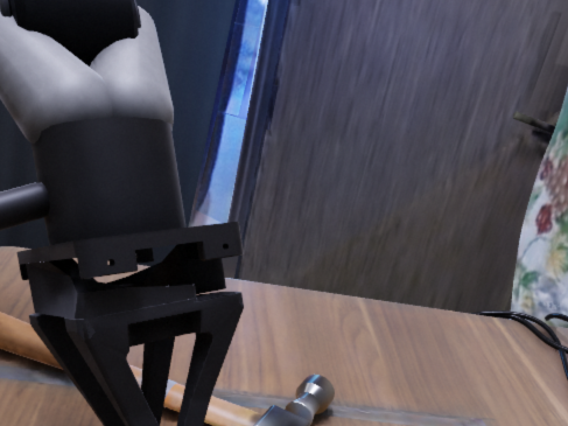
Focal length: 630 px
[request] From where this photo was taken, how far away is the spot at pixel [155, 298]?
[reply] The spot at pixel [155, 298] is at a depth of 0.24m.
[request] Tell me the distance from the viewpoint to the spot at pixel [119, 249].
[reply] The camera is separated from the spot at pixel [119, 249] by 0.22m.
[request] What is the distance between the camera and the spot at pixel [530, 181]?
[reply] The spot at pixel [530, 181] lies at roughly 1.96m from the camera.
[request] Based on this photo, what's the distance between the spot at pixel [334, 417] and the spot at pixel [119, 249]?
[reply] The actual distance between the spot at pixel [334, 417] and the spot at pixel [119, 249] is close to 0.32m.
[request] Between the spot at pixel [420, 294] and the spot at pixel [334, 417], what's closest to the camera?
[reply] In the depth comparison of the spot at pixel [420, 294] and the spot at pixel [334, 417], the closer one is the spot at pixel [334, 417].
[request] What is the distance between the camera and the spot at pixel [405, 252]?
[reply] Seen from the camera, the spot at pixel [405, 252] lies at a depth of 2.01m.
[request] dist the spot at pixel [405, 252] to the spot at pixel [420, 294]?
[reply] As the crow flies, the spot at pixel [405, 252] to the spot at pixel [420, 294] is 0.17m.
